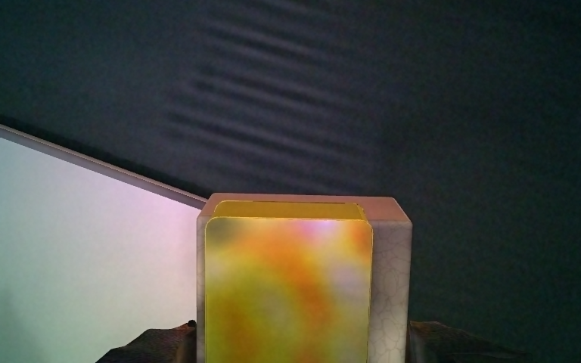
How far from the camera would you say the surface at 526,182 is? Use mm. 200
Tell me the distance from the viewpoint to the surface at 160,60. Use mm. 191
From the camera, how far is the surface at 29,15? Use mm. 188
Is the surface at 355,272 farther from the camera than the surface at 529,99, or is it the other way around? surface at 529,99
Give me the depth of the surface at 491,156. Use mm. 198
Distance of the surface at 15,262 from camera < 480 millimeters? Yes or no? yes
